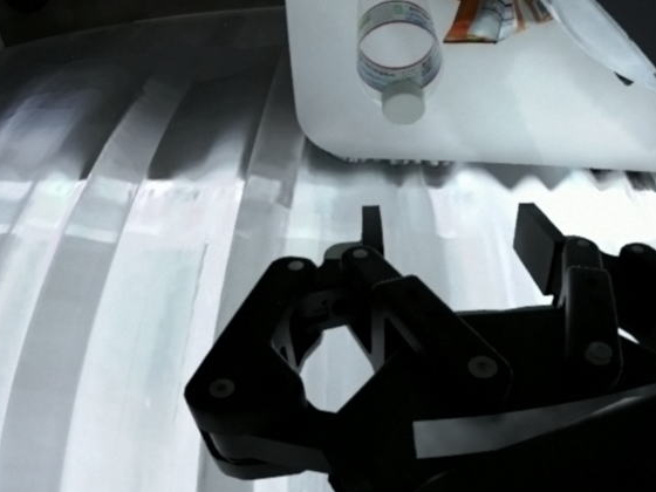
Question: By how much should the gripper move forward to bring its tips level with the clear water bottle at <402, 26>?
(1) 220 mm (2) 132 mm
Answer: 2

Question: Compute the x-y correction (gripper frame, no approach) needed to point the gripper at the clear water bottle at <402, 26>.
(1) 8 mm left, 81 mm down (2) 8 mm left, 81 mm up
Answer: 2

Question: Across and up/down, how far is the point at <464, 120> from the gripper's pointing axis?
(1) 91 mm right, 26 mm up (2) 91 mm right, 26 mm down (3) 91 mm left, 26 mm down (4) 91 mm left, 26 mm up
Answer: 2

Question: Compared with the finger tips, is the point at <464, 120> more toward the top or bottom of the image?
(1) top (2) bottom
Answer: 1

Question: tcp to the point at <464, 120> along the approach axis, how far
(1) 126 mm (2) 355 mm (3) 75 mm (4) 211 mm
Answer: 2

